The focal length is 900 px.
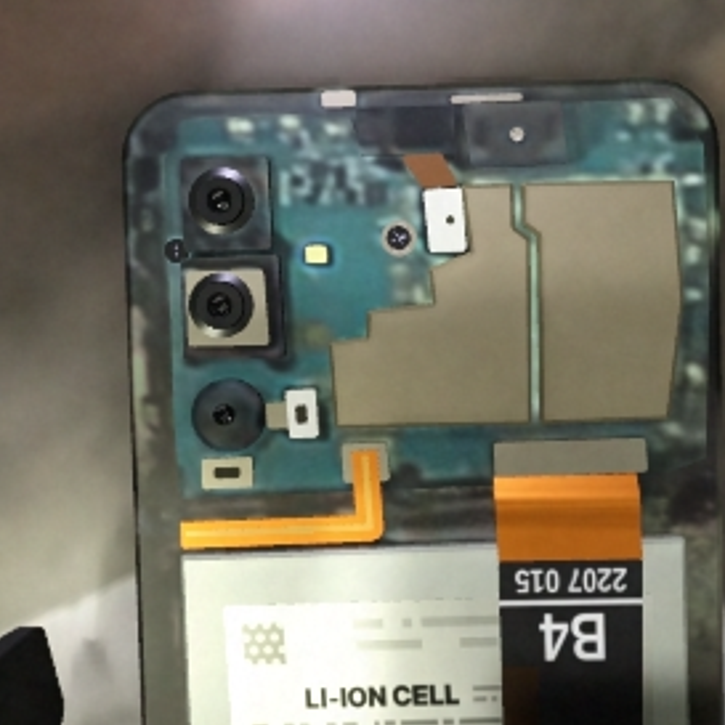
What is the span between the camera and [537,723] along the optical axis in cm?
11.2

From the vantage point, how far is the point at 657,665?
110 millimetres

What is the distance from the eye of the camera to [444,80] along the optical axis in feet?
0.369

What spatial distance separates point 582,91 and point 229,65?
0.045 meters

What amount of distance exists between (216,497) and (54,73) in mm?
59

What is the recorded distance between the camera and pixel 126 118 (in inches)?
4.60

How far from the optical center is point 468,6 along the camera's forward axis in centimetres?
11.1

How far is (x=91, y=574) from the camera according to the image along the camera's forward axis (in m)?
0.124

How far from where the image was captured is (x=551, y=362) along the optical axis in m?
0.108

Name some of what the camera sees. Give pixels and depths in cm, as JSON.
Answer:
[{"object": "disassembled phone", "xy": [367, 535], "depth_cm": 11.2}]

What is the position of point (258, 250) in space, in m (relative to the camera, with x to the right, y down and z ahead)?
(-0.013, -0.014, 0.111)

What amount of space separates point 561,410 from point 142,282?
54mm

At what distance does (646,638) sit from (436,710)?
2.7 centimetres

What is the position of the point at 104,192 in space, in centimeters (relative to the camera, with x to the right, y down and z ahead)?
(-3.3, -2.2, 11.8)

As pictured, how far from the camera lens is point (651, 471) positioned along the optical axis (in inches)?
4.30
